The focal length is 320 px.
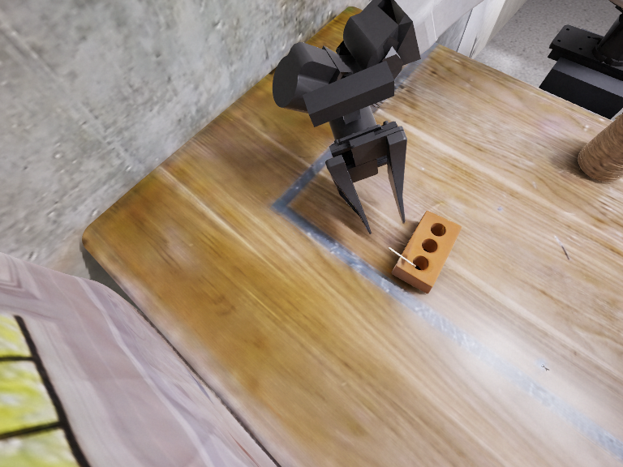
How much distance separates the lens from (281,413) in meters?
0.405

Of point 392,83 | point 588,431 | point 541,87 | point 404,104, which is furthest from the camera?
point 541,87

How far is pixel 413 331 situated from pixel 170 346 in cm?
33.7

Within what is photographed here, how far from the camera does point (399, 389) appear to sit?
0.407 meters

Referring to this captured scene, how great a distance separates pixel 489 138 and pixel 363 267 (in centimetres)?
32.3

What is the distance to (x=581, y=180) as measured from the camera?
51.1 centimetres

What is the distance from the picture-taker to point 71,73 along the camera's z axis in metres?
0.396

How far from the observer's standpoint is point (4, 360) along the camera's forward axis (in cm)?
19.0

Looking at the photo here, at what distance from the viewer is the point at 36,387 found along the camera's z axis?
0.188m

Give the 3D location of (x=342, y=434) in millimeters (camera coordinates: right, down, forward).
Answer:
(38, 244, 391)

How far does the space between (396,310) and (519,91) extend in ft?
1.564

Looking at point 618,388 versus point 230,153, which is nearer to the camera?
point 618,388

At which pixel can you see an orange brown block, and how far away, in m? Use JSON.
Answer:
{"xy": [432, 229], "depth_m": 0.476}

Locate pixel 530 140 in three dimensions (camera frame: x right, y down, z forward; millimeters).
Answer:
(370, -157, 548)

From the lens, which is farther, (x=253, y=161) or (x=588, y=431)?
(x=253, y=161)

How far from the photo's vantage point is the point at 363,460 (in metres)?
0.379

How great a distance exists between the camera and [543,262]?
46.2cm

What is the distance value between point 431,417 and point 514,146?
447mm
